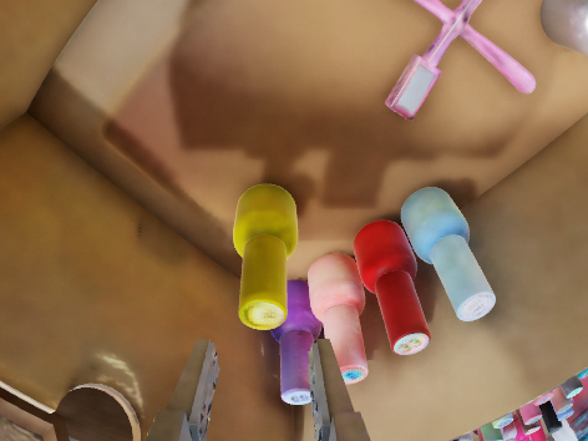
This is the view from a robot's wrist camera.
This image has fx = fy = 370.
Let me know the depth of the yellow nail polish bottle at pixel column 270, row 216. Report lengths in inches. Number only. 6.5
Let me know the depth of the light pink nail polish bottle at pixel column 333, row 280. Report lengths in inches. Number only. 7.8
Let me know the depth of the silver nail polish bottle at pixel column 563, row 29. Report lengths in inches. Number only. 4.8
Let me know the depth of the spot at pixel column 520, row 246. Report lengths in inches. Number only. 6.2
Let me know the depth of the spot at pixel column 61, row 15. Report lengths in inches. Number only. 4.3
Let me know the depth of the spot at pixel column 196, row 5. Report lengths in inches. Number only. 5.3
